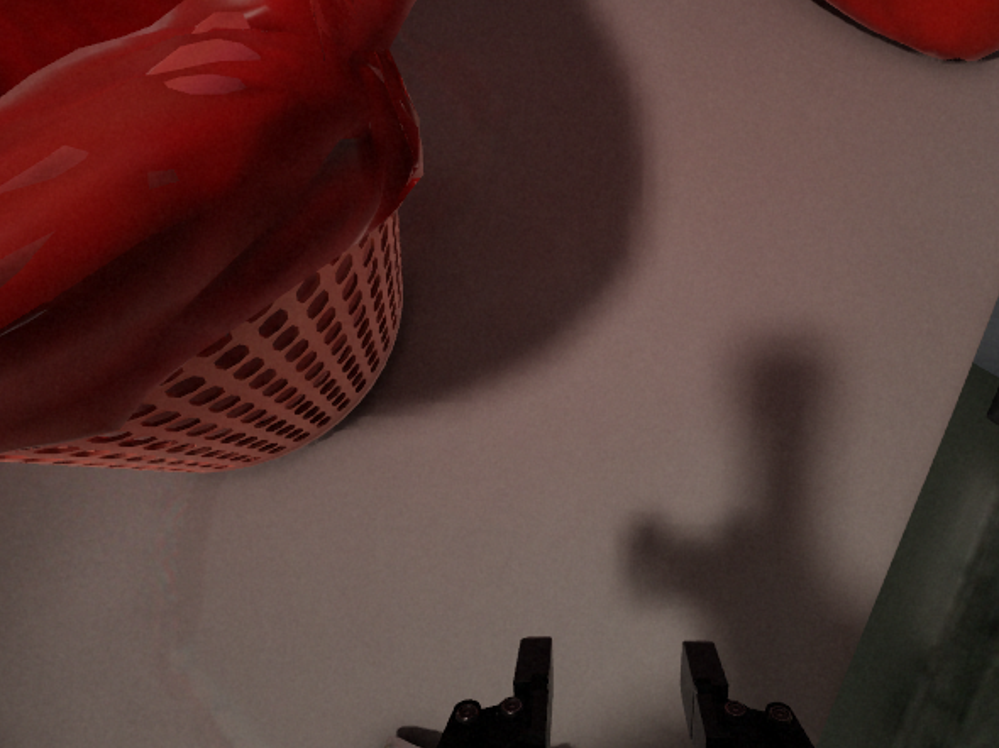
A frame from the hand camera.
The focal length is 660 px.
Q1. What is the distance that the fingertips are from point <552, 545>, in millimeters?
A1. approximately 179 millimeters

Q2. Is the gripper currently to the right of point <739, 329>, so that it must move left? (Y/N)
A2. N

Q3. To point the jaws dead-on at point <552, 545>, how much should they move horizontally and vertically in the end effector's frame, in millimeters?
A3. left 25 millimeters / down 57 millimeters

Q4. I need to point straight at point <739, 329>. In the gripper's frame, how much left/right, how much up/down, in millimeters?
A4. right 84 millimeters / up 45 millimeters

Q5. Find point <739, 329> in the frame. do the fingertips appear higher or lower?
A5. lower

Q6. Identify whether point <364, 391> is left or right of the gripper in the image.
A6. left

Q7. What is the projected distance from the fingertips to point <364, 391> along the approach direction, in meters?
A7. approximately 0.196 meters

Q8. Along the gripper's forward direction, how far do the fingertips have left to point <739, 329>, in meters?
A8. approximately 0.243 meters

